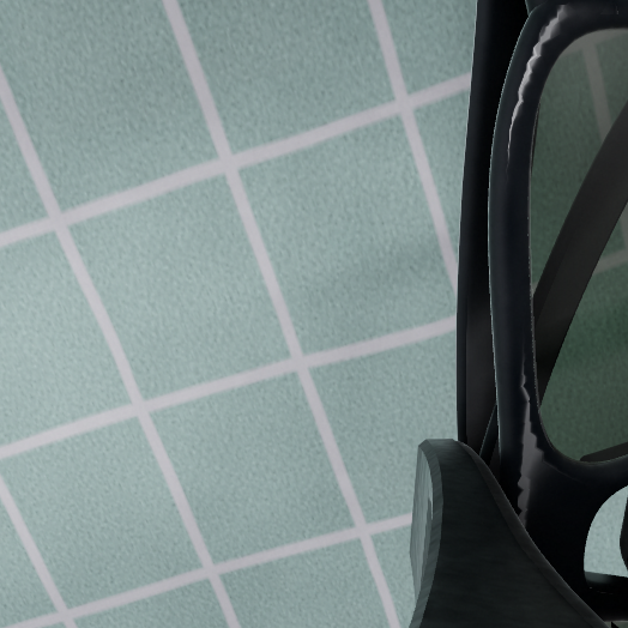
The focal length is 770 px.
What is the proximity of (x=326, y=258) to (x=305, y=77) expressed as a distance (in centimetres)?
3.9

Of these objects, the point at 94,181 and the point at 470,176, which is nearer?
the point at 470,176

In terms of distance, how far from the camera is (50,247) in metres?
0.171

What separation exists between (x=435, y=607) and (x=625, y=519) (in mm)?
65

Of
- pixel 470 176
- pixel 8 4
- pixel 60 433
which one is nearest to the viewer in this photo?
pixel 470 176

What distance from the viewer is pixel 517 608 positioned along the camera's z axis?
0.065 m

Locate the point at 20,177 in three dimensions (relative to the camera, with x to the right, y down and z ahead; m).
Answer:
(-0.064, -0.030, 0.167)

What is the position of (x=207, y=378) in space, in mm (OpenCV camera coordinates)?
(-25, 15, 180)

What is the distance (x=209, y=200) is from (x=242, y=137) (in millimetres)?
16

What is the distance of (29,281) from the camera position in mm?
173

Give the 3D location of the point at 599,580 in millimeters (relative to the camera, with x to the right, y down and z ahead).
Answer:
(40, 37, 107)

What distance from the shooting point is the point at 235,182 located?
169mm

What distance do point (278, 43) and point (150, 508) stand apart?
0.113 meters

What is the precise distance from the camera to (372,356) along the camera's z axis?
18.0cm

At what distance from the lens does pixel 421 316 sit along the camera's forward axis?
6.99 inches

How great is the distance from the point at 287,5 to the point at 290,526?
121 mm

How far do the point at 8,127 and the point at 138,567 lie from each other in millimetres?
111

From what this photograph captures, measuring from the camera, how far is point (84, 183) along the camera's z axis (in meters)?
0.168

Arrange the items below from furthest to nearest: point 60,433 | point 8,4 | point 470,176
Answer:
point 60,433, point 8,4, point 470,176

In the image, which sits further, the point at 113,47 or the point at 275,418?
the point at 275,418

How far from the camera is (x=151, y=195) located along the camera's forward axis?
0.169 meters

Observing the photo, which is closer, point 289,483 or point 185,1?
point 185,1

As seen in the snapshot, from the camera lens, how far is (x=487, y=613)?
0.209 feet
